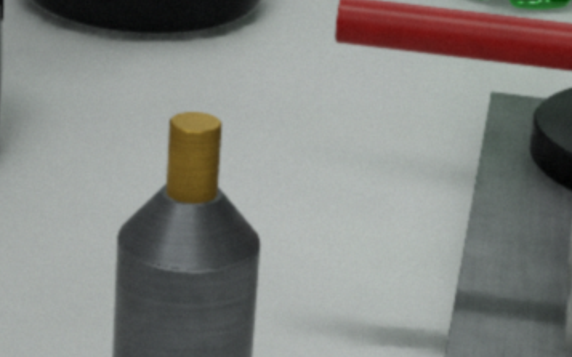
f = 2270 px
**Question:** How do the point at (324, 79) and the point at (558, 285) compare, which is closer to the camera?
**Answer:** It's the point at (558, 285).

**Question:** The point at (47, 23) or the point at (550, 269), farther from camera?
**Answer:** The more distant is the point at (47, 23).

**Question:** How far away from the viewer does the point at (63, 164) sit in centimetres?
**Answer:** Depth: 71.7 cm.

